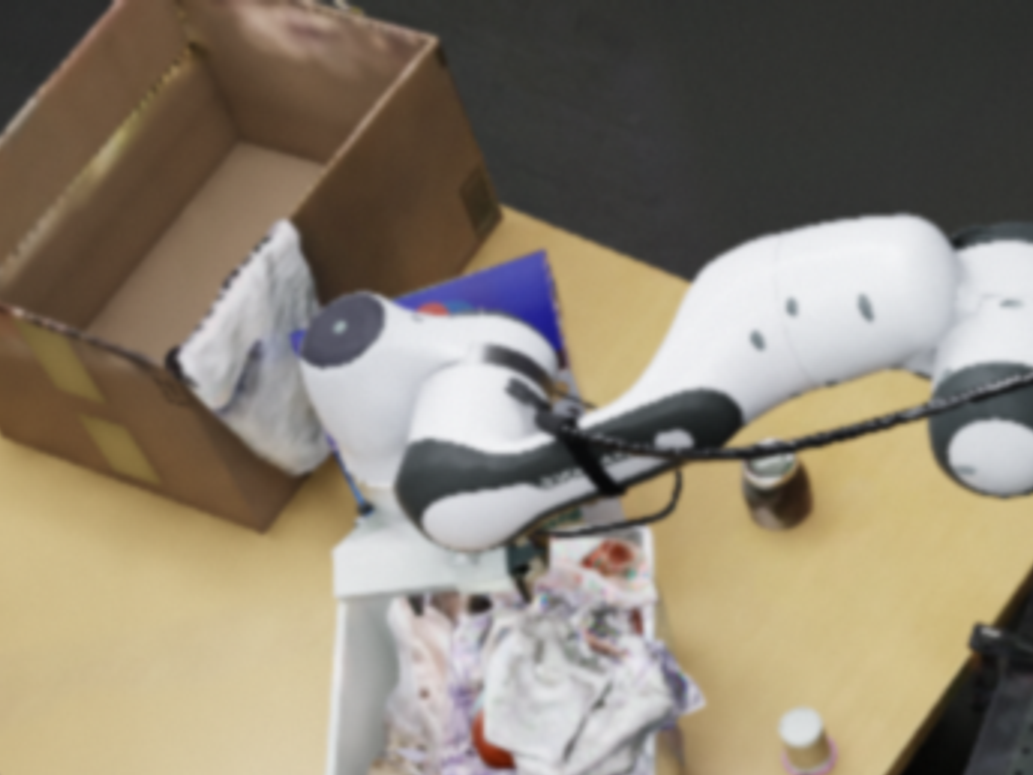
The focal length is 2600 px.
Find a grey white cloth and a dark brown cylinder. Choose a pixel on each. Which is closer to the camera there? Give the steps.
Grey white cloth: pixel (590, 734), depth ≈ 221.3 cm
Dark brown cylinder: pixel (770, 503), depth ≈ 251.3 cm
Depths: 221.3 < 251.3
Answer: grey white cloth
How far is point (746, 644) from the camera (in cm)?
248.3
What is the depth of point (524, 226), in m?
2.827
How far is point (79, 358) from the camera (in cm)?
250.1
